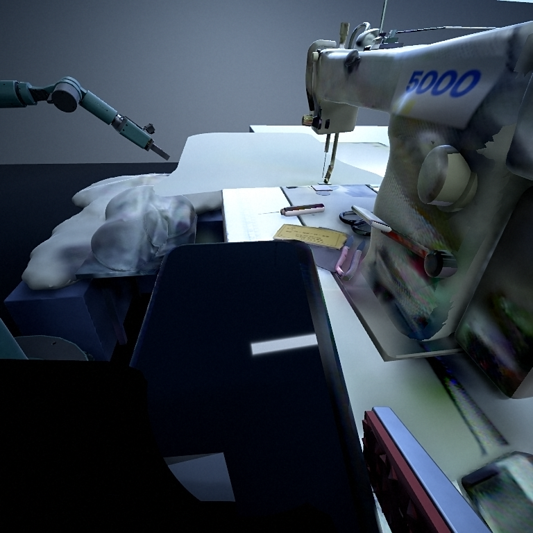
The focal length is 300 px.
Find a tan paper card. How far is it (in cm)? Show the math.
Location: (314, 239)
Opposite edges: (278, 229), (346, 242)
Apparent size = sqrt((346 - 278)**2 + (242 - 229)**2) = 69 px
Physical size ~ 9.2 cm
Distance = focal length * physical size / apparent size = 300 * 9.2 / 69 = 40.0 cm
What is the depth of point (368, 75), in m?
0.327
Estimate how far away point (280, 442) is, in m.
0.079
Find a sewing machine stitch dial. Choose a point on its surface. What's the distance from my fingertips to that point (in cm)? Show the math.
Where the fingertips would meet: at (235, 437), depth ~ 8.4 cm
Sewing machine stitch dial: at (444, 168), depth ~ 19.2 cm
Forward = object depth - fingertip depth = 19.2 - 8.4 = 10.8 cm
Right of the fingertips ~ 12.2 cm
Down from the fingertips ~ -11.1 cm
Straight-line distance = sqrt(forward**2 + right**2 + down**2) = sqrt(10.8**2 + 12.2**2 + (-11.1)**2) = 19.7 cm
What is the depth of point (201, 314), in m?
0.112
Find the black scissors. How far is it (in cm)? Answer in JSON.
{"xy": [359, 224], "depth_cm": 42.0}
